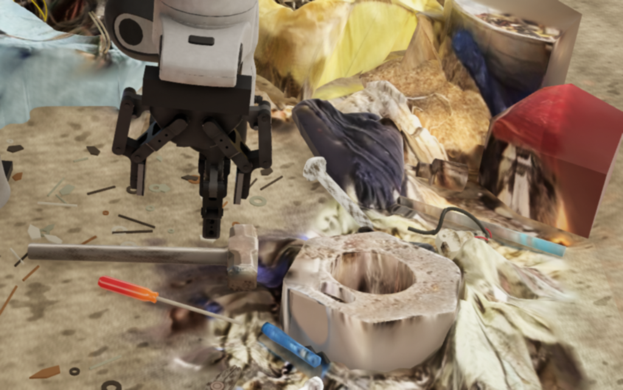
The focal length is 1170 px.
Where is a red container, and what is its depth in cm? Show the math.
Location: (529, 142)
Endpoints: (488, 129), (612, 172)
Size in the image = √((612 - 488)² + (172 - 129)²) = 131 px
Real size ≈ 19.9 cm
Distance = focal length · real size / size in the image = 1170 · 19.9 / 131 = 177.7 cm
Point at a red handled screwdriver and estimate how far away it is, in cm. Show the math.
Location: (130, 289)
Endpoints: (98, 280), (242, 323)
Size in the image = √((242 - 98)² + (323 - 280)²) = 150 px
Real size ≈ 19.2 cm
Distance = focal length · real size / size in the image = 1170 · 19.2 / 150 = 149.8 cm
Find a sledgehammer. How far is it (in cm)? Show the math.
Location: (247, 263)
Endpoints: (27, 257), (257, 257)
Size in the image = 257 - 27 = 230 px
Real size ≈ 29.5 cm
Distance = focal length · real size / size in the image = 1170 · 29.5 / 230 = 150.1 cm
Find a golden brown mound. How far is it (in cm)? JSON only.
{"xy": [446, 108], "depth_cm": 189.7}
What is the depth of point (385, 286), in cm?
153.0
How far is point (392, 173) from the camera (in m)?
1.74
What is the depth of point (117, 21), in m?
1.34
